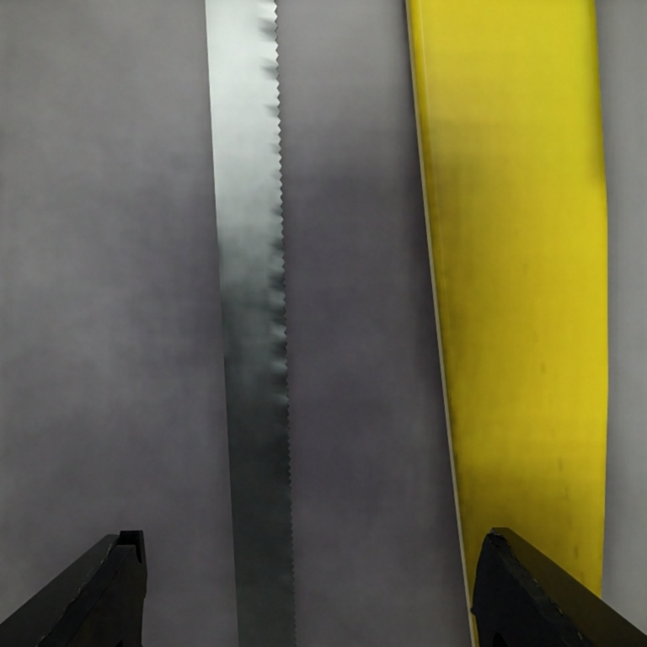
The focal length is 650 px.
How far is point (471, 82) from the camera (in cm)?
10.1
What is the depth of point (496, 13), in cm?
9.9
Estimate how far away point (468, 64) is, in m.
0.101
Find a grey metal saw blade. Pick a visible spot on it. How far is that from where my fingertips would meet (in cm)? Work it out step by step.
Where the fingertips would meet: pixel (310, 565), depth ≈ 9.4 cm
Grey metal saw blade: pixel (253, 347), depth ≈ 11.8 cm
Ahead = object depth - fingertip depth = 11.8 - 9.4 = 2.4 cm
Right of the fingertips ≈ -1.1 cm
Down from the fingertips ≈ -3.1 cm
Total distance = √(ahead² + right² + down²) = √(2.4² + (-1.1)² + (-3.1)²) = 4.1 cm
